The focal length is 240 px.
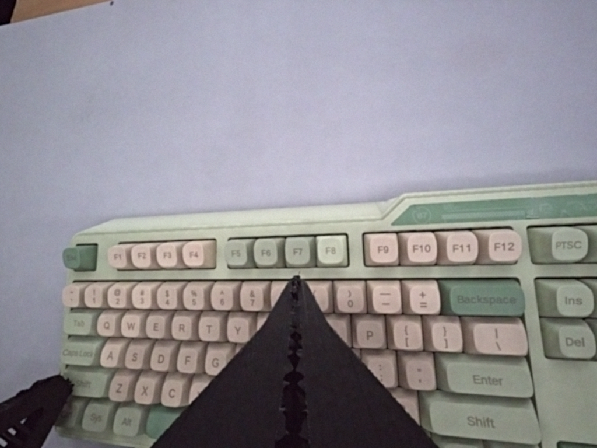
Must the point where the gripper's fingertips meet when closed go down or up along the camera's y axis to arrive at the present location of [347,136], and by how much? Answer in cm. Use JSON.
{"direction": "up", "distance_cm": 9.5}

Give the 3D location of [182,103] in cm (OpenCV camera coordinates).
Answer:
(-10.8, -11.3, 22.8)

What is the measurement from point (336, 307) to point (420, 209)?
7.3cm

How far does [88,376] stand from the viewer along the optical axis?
16.4 centimetres

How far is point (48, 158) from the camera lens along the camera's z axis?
0.248m

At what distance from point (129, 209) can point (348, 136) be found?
0.656ft

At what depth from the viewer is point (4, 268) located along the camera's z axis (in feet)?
0.765

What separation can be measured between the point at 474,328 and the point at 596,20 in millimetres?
231

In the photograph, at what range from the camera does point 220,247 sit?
0.160 m

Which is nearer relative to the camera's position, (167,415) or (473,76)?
(167,415)

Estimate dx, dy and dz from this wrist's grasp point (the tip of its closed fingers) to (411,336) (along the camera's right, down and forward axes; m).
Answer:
(0.060, 0.033, 0.030)

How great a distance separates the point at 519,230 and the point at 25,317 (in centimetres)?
37.9

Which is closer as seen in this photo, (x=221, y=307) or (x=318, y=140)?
(x=221, y=307)

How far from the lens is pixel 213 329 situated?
15.0cm

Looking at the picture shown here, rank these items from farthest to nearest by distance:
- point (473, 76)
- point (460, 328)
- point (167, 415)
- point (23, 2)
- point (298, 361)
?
point (23, 2)
point (473, 76)
point (167, 415)
point (460, 328)
point (298, 361)

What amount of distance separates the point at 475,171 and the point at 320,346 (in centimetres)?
17.4

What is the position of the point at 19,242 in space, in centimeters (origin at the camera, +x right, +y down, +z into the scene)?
(-26.9, 1.8, 23.6)

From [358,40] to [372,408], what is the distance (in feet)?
0.817

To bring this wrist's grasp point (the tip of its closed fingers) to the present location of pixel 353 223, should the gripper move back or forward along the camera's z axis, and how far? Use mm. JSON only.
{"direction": "forward", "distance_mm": 47}

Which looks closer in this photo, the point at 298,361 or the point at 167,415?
the point at 298,361

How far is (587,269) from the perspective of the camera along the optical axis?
0.121 metres

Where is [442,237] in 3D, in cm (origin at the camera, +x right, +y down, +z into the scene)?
(7.6, 0.7, 12.9)

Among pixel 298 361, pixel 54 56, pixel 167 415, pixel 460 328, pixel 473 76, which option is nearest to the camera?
pixel 298 361

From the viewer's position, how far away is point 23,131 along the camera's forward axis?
0.864 feet

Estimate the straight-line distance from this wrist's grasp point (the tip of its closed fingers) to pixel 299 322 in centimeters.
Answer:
3.5

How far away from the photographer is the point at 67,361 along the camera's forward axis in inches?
6.54

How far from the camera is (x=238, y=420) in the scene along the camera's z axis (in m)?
0.036
